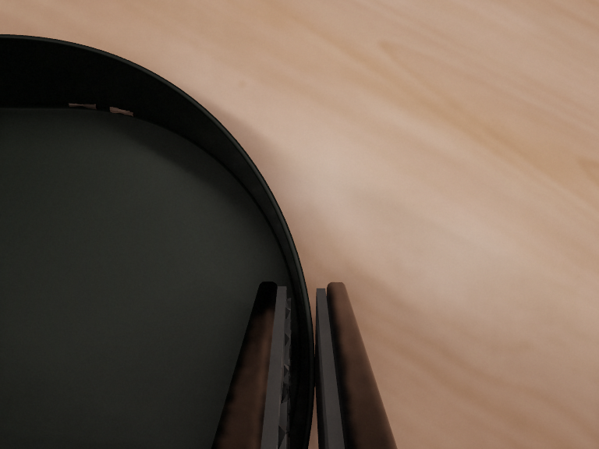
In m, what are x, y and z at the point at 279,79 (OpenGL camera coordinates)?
(-0.007, 0.049, -0.123)

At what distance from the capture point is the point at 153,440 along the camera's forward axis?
96mm

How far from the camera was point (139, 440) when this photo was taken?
9.6 centimetres

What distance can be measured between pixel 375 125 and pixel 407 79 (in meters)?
0.021

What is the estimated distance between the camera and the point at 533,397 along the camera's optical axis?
0.103m

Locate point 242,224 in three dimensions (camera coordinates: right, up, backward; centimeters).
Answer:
(-1.7, 0.0, -10.9)

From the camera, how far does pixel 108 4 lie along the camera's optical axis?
0.128 meters

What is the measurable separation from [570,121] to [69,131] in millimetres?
163

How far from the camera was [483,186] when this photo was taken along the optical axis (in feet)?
0.380

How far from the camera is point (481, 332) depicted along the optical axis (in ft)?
0.348

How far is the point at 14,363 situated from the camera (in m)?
0.100

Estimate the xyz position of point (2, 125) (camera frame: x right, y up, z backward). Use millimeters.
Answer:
(-94, 32, -116)

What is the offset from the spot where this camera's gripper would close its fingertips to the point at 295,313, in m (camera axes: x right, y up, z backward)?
(-0.002, -0.001, -0.017)

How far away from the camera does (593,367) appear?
10.4cm

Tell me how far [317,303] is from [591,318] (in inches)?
3.50

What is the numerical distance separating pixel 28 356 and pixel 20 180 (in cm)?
5.2

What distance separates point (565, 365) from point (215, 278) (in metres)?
0.104

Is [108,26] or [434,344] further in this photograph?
[108,26]

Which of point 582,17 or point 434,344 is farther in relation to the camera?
point 582,17

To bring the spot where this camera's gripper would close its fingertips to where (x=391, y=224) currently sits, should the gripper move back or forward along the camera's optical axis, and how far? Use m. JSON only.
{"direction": "forward", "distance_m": 0.026}

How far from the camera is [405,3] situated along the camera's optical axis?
0.427 feet

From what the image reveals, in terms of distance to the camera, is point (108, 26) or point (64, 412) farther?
point (108, 26)

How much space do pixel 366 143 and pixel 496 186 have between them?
4.3 cm

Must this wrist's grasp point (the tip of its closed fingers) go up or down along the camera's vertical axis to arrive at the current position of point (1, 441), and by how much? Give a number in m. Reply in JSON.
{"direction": "down", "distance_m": 0.032}

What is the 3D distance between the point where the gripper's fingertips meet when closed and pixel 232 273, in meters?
0.030
